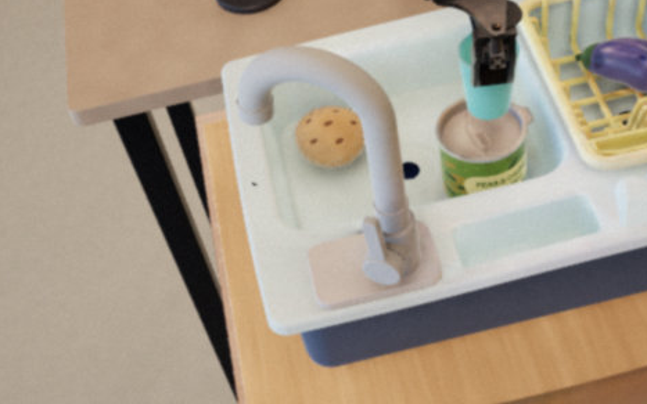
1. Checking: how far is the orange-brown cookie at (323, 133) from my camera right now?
Roughly 801 mm.
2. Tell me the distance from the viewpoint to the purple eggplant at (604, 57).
Its depth is about 794 mm.
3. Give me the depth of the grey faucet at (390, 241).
637 mm.
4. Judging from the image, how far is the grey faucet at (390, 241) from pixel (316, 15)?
About 423 mm.
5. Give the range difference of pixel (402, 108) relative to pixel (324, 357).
Looks like 140 mm.
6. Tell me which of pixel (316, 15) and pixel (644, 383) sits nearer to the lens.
Pixel (644, 383).
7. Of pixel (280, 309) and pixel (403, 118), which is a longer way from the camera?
It's pixel (403, 118).
